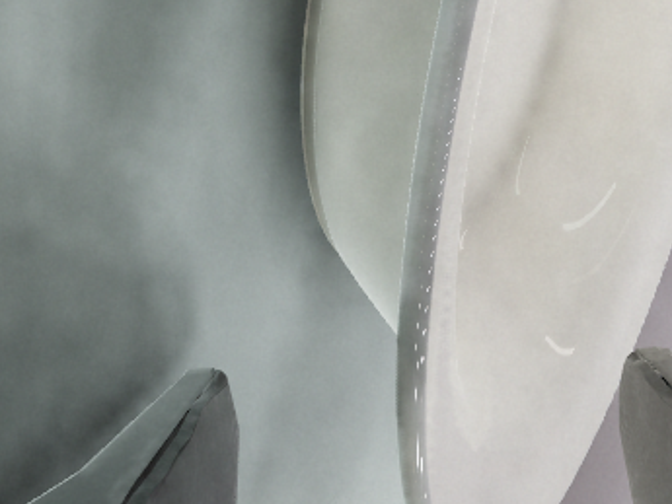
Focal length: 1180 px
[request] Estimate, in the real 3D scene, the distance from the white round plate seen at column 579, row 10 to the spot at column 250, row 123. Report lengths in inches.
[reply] about 4.3 inches
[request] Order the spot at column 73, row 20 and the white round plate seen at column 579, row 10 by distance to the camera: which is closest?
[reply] the spot at column 73, row 20
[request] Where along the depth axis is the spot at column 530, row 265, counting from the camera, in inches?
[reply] about 9.1 inches
